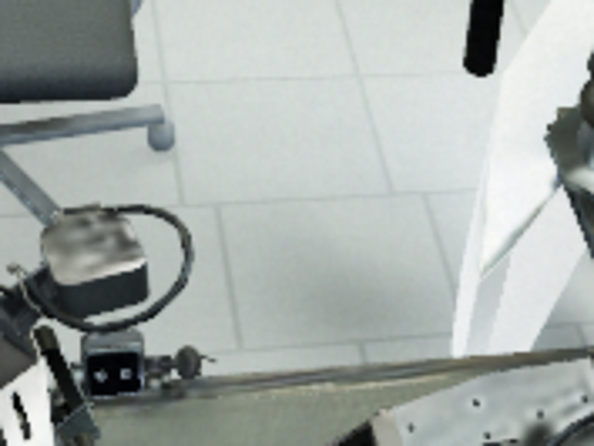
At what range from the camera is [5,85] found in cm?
193.3

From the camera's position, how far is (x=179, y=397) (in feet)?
3.787

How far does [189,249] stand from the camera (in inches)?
29.77

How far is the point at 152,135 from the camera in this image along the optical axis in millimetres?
2445

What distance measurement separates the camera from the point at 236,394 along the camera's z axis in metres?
1.160

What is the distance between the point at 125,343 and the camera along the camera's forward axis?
1119 mm

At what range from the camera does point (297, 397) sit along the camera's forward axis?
1.158 meters

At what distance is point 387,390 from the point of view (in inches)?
46.02

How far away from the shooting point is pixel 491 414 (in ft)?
2.220
